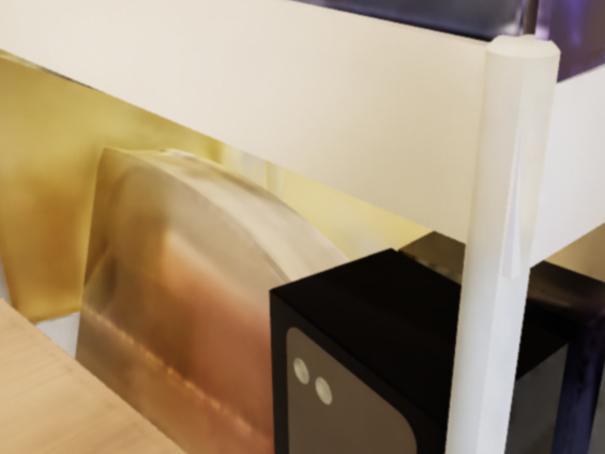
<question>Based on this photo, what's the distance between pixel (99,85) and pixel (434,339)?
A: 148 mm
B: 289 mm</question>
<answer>A</answer>
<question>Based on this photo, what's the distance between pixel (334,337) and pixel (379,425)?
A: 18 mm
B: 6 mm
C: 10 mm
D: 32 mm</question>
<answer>D</answer>
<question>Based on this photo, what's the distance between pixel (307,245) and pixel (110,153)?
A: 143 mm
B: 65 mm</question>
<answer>A</answer>
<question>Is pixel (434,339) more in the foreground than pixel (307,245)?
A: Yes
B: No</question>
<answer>A</answer>
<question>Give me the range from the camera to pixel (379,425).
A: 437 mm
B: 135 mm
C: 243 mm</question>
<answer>C</answer>
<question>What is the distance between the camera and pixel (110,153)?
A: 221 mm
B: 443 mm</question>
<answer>B</answer>
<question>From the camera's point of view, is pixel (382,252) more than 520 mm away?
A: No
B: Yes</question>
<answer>A</answer>
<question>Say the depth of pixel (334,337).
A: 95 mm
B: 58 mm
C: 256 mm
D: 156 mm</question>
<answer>C</answer>
